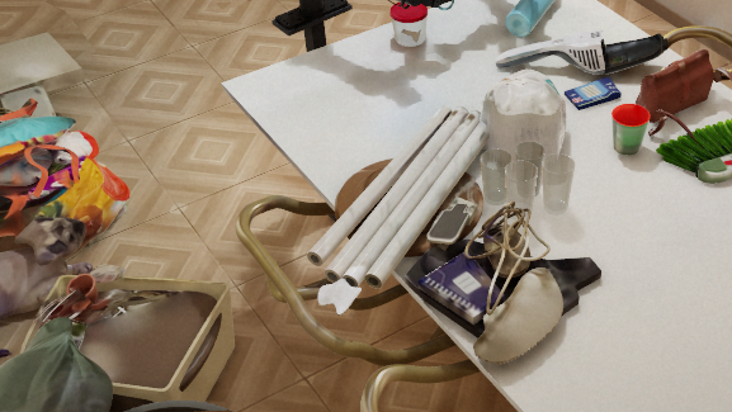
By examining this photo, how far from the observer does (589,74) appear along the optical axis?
2.622m

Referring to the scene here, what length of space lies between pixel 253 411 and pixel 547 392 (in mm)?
1169

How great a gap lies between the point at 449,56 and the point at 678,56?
59.0 cm

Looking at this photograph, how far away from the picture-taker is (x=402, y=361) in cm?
210.2

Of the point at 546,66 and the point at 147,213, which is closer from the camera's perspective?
the point at 546,66

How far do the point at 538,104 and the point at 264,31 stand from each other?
7.175 ft

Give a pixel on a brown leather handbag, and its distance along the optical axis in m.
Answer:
(670,98), 2.415 m

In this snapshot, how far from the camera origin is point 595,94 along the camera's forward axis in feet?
8.318

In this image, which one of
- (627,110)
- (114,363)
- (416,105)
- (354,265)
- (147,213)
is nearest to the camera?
(354,265)

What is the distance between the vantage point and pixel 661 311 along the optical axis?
2.004m

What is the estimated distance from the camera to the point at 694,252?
2117 millimetres

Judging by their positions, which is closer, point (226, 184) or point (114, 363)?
point (114, 363)

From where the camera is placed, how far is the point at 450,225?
2.163 metres

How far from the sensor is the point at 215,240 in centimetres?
336.4

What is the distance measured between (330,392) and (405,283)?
84.7 centimetres

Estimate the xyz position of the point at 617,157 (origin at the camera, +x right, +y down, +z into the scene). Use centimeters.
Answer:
(57.4, -11.1, 236.6)

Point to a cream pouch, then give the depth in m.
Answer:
(510,317), 1.963 m

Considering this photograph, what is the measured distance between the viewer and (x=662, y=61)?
8.674 feet

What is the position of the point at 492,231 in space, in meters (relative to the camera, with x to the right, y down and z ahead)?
(0.257, 0.051, 2.121)
